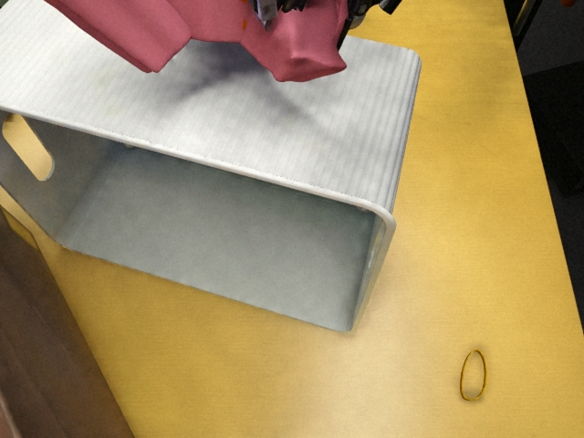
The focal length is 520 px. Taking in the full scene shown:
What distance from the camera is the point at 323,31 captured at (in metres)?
0.302

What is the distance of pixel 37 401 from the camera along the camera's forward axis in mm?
356

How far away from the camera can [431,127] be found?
714 mm

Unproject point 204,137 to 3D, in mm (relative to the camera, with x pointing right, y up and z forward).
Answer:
(-62, 58, 369)

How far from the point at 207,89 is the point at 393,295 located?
1.122ft

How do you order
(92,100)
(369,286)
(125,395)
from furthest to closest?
(125,395)
(369,286)
(92,100)

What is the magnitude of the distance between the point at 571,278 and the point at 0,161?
137.3 centimetres

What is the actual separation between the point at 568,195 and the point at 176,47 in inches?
55.30

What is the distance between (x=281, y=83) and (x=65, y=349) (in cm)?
32.3

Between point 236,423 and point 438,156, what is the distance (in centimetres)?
42.1

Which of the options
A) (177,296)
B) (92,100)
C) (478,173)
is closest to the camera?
(92,100)

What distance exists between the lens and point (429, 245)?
2.089 ft

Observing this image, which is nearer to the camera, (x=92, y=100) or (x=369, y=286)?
(x=92, y=100)

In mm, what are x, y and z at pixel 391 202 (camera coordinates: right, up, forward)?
(68, 12, 355)

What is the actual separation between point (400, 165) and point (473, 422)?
1.079ft

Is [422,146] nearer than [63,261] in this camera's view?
No

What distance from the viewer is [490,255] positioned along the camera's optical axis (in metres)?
0.630

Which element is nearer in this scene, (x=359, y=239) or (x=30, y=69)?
(x=30, y=69)

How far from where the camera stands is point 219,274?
620 millimetres

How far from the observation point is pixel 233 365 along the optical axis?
1.892ft

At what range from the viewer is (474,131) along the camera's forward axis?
71.0cm

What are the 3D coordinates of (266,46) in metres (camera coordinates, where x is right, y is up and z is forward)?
(-0.015, 0.100, 0.300)

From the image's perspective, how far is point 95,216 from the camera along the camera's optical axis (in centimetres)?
65.7
